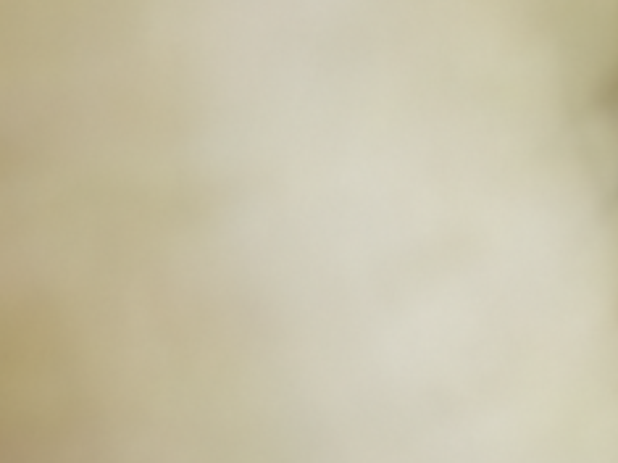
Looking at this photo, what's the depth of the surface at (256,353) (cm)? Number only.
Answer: 3.9
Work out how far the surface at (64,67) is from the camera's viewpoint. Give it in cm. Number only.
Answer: 3.9
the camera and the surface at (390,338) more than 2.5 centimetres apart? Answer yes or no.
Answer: yes
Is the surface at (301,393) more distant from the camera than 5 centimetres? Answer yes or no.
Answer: no
